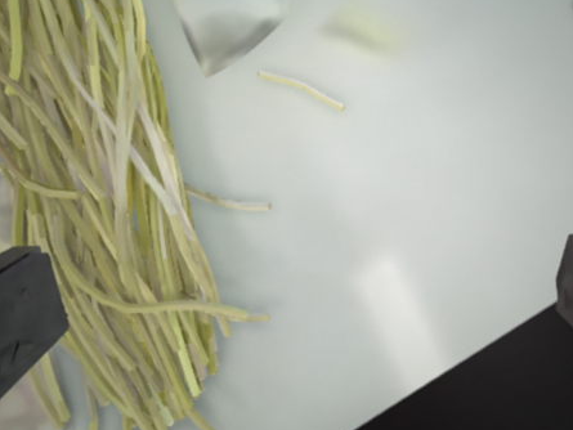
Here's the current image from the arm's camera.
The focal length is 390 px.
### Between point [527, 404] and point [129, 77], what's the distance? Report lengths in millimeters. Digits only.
1073

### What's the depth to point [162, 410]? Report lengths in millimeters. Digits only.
222

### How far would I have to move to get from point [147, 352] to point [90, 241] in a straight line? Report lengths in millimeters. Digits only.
66

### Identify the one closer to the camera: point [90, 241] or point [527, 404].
point [90, 241]

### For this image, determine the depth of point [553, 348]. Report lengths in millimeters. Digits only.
892

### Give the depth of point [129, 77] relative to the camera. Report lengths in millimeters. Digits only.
219

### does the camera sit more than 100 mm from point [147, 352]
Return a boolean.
true

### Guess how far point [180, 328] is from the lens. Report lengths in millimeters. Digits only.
229

